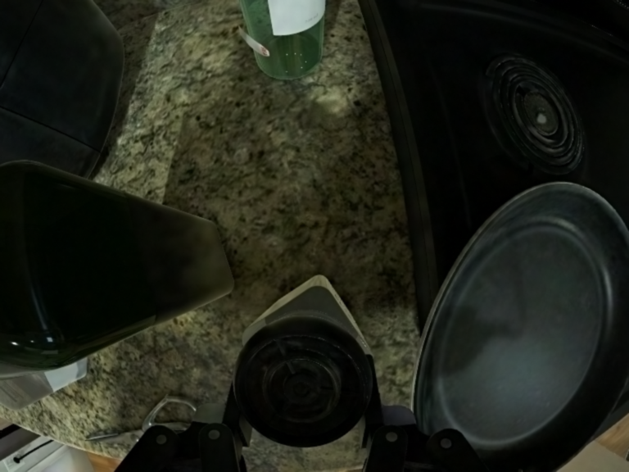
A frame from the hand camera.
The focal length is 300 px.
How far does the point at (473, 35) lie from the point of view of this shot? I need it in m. Roughly 0.244 m.
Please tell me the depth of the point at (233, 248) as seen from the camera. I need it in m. 0.276 m from the camera.
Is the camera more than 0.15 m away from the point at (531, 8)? yes
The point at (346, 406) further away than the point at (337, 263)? no
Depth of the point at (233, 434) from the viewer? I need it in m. That's 0.087 m.
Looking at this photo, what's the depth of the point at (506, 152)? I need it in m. 0.238 m.
